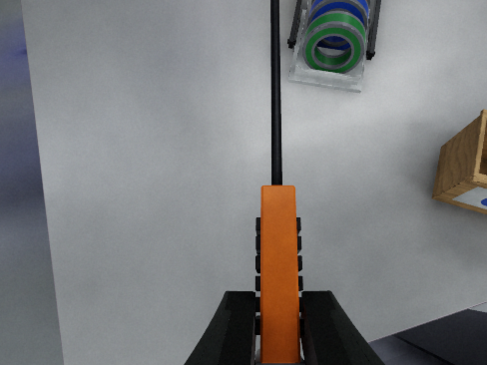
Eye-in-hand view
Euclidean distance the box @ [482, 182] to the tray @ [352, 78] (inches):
5
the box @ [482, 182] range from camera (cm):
16
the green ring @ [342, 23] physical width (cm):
4
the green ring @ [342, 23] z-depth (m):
0.18
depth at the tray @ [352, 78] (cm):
22
